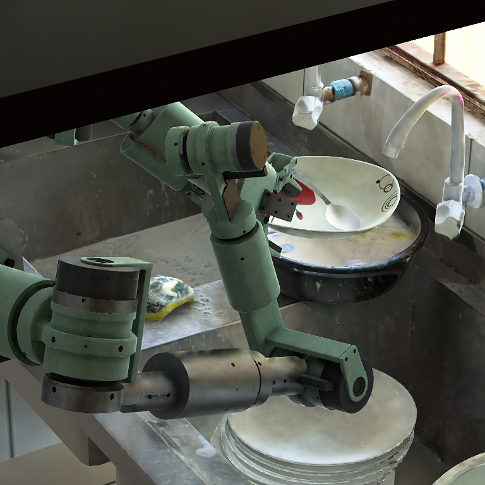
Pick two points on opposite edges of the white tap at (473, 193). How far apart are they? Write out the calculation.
Real span: about 4.8 cm
Edge pixels: (473, 175), (473, 208)
Span in pixels = 208 - 175 = 33 px
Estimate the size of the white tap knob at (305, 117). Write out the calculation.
Real span: about 5.7 cm
Edge pixels: (301, 131), (312, 96)
Span in pixels = sqrt((312 - 301)^2 + (131 - 96)^2) = 37 px
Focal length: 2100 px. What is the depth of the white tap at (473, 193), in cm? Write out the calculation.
Distance = focal length * real span / span in pixels = 2100 * 4.8 / 33 = 305.5 cm
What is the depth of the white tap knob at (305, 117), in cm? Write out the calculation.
Distance = focal length * real span / span in pixels = 2100 * 5.7 / 37 = 323.5 cm
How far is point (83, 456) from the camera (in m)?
3.125
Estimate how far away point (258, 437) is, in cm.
294.2
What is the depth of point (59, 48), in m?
1.381
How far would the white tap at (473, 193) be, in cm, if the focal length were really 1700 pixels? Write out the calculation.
Distance = focal length * real span / span in pixels = 1700 * 4.8 / 33 = 247.3 cm
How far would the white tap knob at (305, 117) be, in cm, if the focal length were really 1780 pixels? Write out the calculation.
Distance = focal length * real span / span in pixels = 1780 * 5.7 / 37 = 274.2 cm
